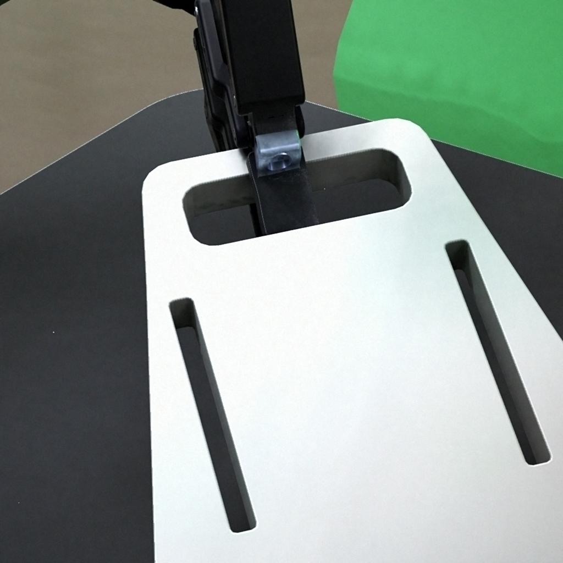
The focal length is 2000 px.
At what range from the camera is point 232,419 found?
2.356 ft

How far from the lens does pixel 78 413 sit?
2.865 feet

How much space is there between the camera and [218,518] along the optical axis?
2.281 ft

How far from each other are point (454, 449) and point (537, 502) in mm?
35

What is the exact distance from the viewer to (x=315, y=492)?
0.70 metres

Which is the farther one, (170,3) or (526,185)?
(526,185)

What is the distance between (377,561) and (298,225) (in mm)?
147

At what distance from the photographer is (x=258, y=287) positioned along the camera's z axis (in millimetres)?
751

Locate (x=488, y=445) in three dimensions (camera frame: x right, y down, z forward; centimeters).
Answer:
(7.4, 5.9, 71.3)

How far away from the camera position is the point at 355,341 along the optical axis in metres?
0.74

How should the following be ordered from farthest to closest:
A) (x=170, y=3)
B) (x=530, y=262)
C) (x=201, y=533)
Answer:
(x=530, y=262), (x=170, y=3), (x=201, y=533)

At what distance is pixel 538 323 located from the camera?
74.3 centimetres

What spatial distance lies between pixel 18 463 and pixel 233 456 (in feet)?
0.52

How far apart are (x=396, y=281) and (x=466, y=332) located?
0.03 m

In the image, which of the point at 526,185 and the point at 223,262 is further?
the point at 526,185

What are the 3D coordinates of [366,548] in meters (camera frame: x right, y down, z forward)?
(0.029, 0.092, 0.689)

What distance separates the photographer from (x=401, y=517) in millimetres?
696

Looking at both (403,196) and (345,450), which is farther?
(403,196)

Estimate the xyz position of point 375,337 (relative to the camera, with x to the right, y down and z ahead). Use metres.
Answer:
(0.035, 0.021, 0.739)

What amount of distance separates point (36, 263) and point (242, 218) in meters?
0.11

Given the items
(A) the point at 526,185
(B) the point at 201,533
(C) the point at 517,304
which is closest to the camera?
(B) the point at 201,533

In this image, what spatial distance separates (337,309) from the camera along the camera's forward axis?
29.36 inches

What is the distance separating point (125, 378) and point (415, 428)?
213 millimetres
